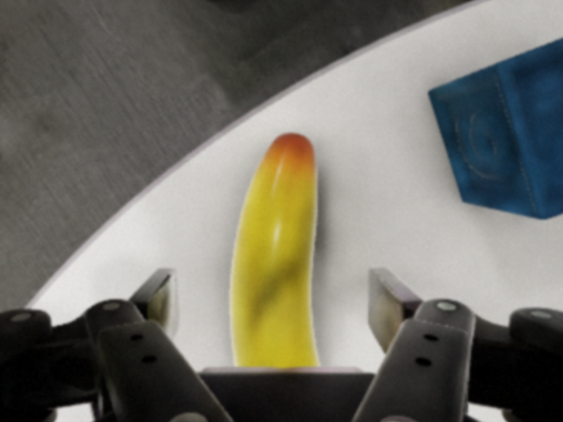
A straight line from the blue cube at (x=546, y=161) to the yellow banana at (x=279, y=183) would be 3.6 in long.
As for the blue cube at (x=546, y=161) and the spot at pixel (x=63, y=419), the farther away is the spot at pixel (x=63, y=419).
The extra depth of the spot at pixel (x=352, y=315) over the yellow banana at (x=279, y=183) is 1.5 in.
